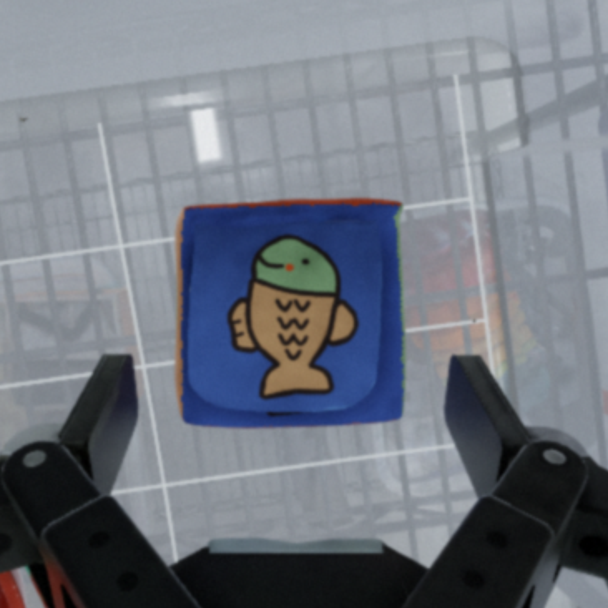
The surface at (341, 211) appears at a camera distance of 18.8 cm.
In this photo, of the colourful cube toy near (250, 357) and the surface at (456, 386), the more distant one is the colourful cube toy near (250, 357).
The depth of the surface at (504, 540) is 8.9 cm.
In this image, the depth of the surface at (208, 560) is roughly 9.3 cm.
